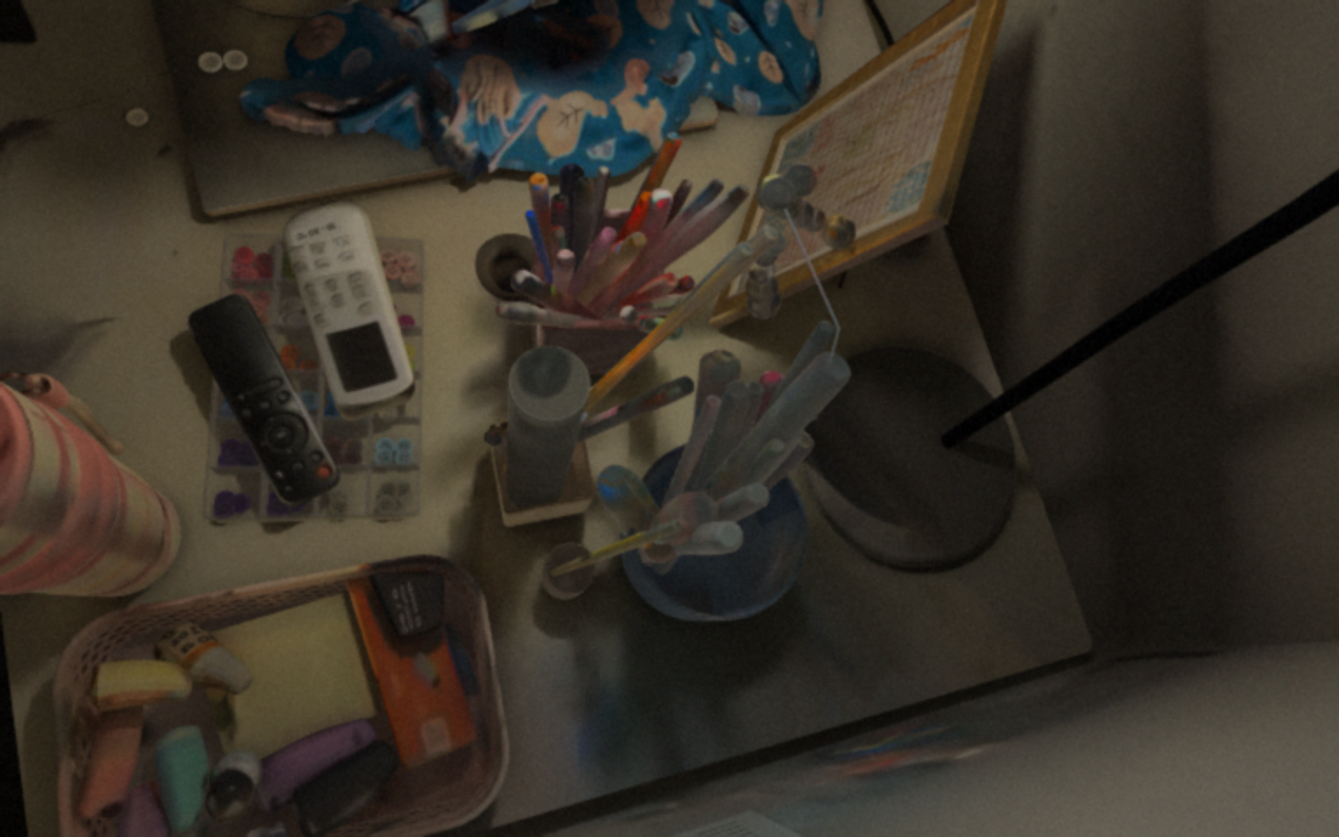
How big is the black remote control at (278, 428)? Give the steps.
Physical size ≈ 14.1 cm
Edge pixels: (212, 302), (315, 497)
Size in pixels = sqrt((315 - 212)^2 + (497 - 302)^2) = 221 px
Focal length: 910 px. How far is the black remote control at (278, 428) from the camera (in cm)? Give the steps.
Distance from the camera = focal length * physical size / size in pixels = 910 * 14.1 / 221 = 58.1 cm
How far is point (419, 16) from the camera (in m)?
0.655
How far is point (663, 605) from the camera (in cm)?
56.6
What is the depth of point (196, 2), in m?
0.643
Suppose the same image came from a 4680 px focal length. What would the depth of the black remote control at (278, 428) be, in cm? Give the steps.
Distance from the camera = focal length * physical size / size in pixels = 4680 * 14.1 / 221 = 298.6 cm
